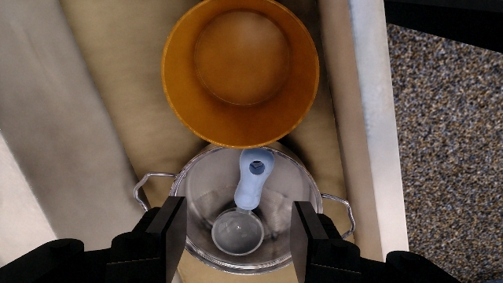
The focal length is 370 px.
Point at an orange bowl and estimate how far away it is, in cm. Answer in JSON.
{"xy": [259, 91], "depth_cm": 23.6}
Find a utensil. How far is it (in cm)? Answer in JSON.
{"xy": [230, 234], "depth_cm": 27.4}
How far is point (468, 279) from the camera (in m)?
0.854
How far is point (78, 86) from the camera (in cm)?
22.0
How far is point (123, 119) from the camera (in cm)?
24.9
